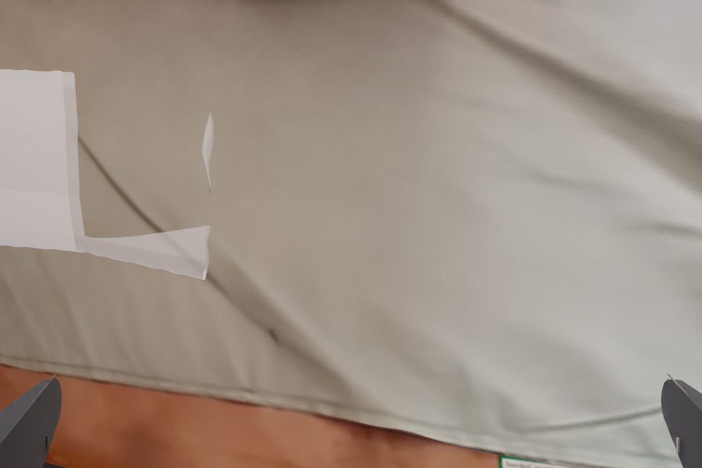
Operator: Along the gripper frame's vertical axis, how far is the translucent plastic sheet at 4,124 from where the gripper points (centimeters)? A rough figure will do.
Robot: down 5 cm
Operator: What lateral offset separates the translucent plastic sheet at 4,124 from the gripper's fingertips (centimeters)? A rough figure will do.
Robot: left 19 cm
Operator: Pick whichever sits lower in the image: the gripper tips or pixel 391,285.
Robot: the gripper tips
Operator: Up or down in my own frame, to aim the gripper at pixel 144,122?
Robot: down
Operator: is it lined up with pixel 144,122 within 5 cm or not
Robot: nope
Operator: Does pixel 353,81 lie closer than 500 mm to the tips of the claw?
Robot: yep
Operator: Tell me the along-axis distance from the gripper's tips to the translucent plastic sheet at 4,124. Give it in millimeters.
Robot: 324 mm
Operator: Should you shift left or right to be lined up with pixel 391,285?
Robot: right
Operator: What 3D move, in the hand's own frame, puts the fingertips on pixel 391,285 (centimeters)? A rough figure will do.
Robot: right 2 cm, down 9 cm and forward 20 cm
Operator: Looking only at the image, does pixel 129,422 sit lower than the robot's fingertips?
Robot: yep
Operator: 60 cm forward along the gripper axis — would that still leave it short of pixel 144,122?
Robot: nope
